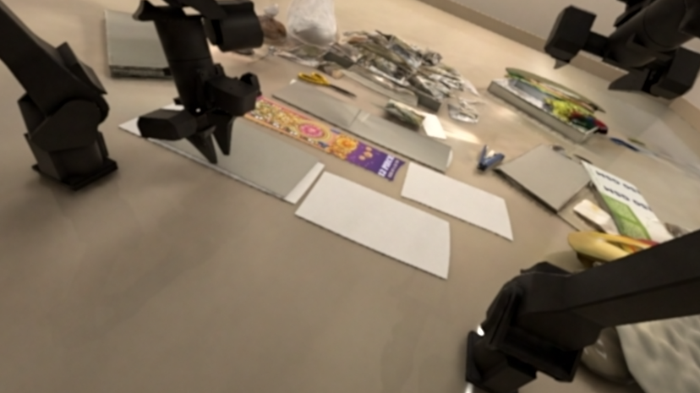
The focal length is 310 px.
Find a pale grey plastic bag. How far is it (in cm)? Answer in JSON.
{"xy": [673, 373], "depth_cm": 41.4}
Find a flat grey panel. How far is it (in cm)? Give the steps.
Pixel: (420, 151)
Endpoints: (282, 88), (448, 159)
Span in the image = √((448 − 282)² + (159 − 88)²) = 181 px
Actual span ≈ 45.4 cm
Depth = focal length × actual span / span in the image = 310 × 45.4 / 181 = 77.8 cm
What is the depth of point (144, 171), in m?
0.465
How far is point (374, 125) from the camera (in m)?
0.779
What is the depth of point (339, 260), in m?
0.447
